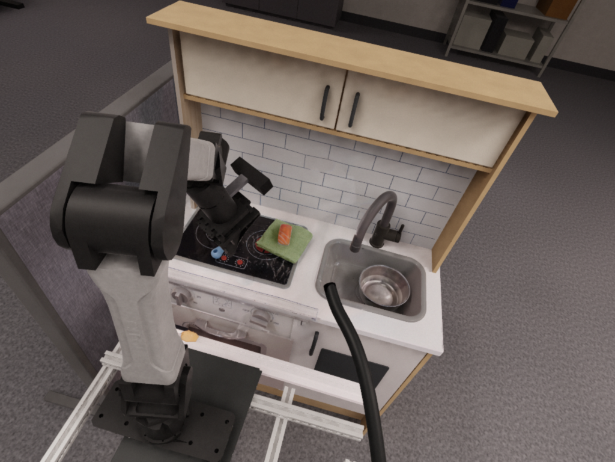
| proximity winner the green towel located at (299, 232) vs point (381, 130) | point (381, 130) |
| proximity winner point (402, 109) vs point (346, 269) | point (402, 109) |
| range to point (564, 422) | 1310 millimeters |
| range to point (341, 356) | 838 millimeters |
| point (2, 171) vs point (185, 395) farther | point (2, 171) |
| point (346, 269) → the green towel located at (299, 232) length | 156 millimeters |
| 3D dist point (341, 356) to point (564, 422) | 1053 millimeters |
